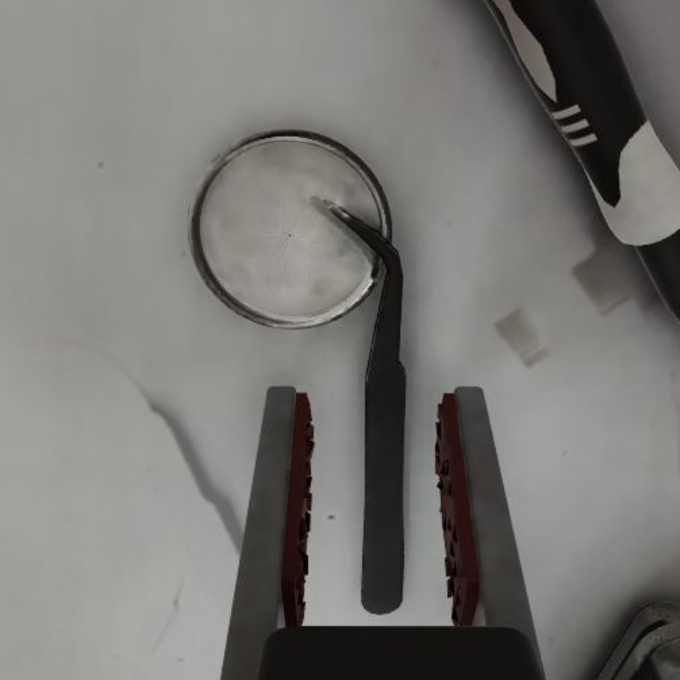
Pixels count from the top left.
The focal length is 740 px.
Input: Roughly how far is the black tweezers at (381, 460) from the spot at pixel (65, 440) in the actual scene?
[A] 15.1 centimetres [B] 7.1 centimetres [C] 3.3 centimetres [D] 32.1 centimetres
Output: [B] 7.1 centimetres
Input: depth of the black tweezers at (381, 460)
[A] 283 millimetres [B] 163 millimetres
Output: [B] 163 millimetres
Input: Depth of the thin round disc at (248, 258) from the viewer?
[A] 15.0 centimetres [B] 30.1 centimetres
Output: [A] 15.0 centimetres
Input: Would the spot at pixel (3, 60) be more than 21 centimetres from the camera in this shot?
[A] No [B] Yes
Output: [A] No
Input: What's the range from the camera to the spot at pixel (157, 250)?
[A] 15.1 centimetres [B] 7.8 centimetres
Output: [A] 15.1 centimetres
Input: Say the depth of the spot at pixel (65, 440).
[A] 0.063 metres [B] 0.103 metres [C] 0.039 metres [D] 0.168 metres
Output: [D] 0.168 metres
